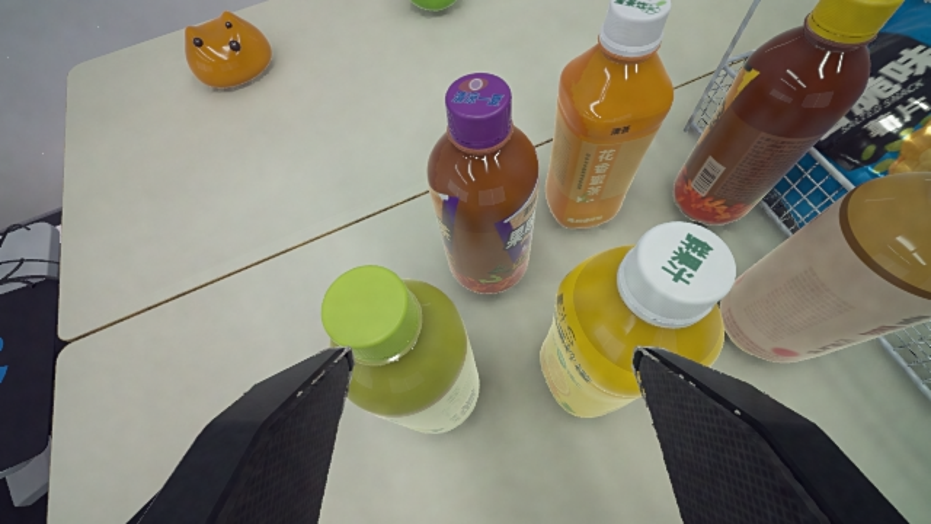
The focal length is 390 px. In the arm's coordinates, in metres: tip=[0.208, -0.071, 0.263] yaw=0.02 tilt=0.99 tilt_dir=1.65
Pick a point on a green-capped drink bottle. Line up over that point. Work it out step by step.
Green-capped drink bottle: pixel (435, 383)
Where the gripper would land: (500, 425)
Gap right in the image ≈ -0.023 m
Gap up in the image ≈ 0.005 m
Image right, in the arm's axes = (cos(yaw), sin(yaw)) = (cos(0.02), sin(0.02)) = (1.000, 0.020)
Image up, in the arm's axes = (-sin(yaw), cos(yaw)) = (-0.020, 1.000)
Move = gap right × image right + gap up × image up = -0.023 × (1.000, 0.020) + 0.005 × (-0.020, 1.000) = (-0.023, 0.005) m
Target = tip + move = (0.208, -0.071) + (-0.023, 0.005) = (0.185, -0.066) m
Distance to move = √((-0.023)² + 0.005²) = 0.024 m
Already lined up (within 0.02 m)? 0.024 ≥ 0.02, so no
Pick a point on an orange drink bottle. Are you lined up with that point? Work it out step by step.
Orange drink bottle: pixel (624, 121)
Where the gripper would land: (500, 425)
Gap right in the image ≈ 0.073 m
Gap up in the image ≈ 0.143 m
Image right, in the arm's axes = (cos(yaw), sin(yaw)) = (cos(0.02), sin(0.02)) = (1.000, 0.020)
Image up, in the arm's axes = (-sin(yaw), cos(yaw)) = (-0.020, 1.000)
Move = gap right × image right + gap up × image up = 0.073 × (1.000, 0.020) + 0.143 × (-0.020, 1.000) = (0.070, 0.144) m
Target = tip + move = (0.208, -0.071) + (0.070, 0.144) = (0.278, 0.073) m
Distance to move = √(0.070² + 0.144²) = 0.160 m
Lined up (within 0.02 m)? 0.160 ≥ 0.02, so no
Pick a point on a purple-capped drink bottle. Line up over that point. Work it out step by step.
Purple-capped drink bottle: pixel (488, 187)
Where the gripper would land: (500, 425)
Gap right in the image ≈ -0.001 m
Gap up in the image ≈ 0.095 m
Image right, in the arm's axes = (cos(yaw), sin(yaw)) = (cos(0.02), sin(0.02)) = (1.000, 0.020)
Image up, in the arm's axes = (-sin(yaw), cos(yaw)) = (-0.020, 1.000)
Move = gap right × image right + gap up × image up = -0.001 × (1.000, 0.020) + 0.095 × (-0.020, 1.000) = (-0.003, 0.095) m
Target = tip + move = (0.208, -0.071) + (-0.003, 0.095) = (0.205, 0.024) m
Distance to move = √((-0.003)² + 0.095²) = 0.095 m
Already lined up (within 0.02 m)? 0.095 ≥ 0.02, so no
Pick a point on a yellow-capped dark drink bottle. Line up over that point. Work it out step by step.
Yellow-capped dark drink bottle: pixel (816, 88)
Where the gripper would land: (500, 425)
Gap right in the image ≈ 0.166 m
Gap up in the image ≈ 0.148 m
Image right, in the arm's axes = (cos(yaw), sin(yaw)) = (cos(0.02), sin(0.02)) = (1.000, 0.020)
Image up, in the arm's axes = (-sin(yaw), cos(yaw)) = (-0.020, 1.000)
Move = gap right × image right + gap up × image up = 0.166 × (1.000, 0.020) + 0.148 × (-0.020, 1.000) = (0.163, 0.151) m
Target = tip + move = (0.208, -0.071) + (0.163, 0.151) = (0.371, 0.080) m
Distance to move = √(0.163² + 0.151²) = 0.222 m
Already lined up (within 0.02 m)? 0.222 ≥ 0.02, so no
